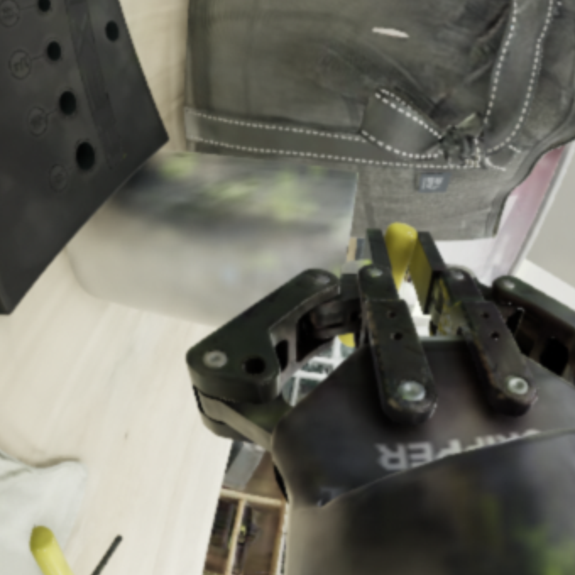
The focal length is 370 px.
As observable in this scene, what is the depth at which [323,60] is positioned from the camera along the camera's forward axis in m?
0.218

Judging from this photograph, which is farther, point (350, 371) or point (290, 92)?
point (290, 92)

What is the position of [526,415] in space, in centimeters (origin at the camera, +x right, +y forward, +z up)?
(5.3, 7.2, -3.3)

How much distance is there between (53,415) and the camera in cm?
18.7

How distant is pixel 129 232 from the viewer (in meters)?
0.176

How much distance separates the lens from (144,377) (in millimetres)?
306

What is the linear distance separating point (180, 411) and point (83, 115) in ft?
1.120

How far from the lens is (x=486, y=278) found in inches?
33.80

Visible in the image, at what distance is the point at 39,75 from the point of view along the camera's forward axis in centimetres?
9.7

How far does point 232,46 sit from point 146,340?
0.244 metres

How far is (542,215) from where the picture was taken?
0.684 m

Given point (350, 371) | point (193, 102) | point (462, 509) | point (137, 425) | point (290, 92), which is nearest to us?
point (462, 509)

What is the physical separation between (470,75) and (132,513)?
0.435 meters

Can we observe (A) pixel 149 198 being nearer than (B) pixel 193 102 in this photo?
Yes

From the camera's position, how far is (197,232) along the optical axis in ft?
0.559

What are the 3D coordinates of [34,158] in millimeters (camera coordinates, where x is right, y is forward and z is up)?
(-90, 105, 39)

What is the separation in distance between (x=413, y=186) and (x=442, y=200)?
3.7 cm
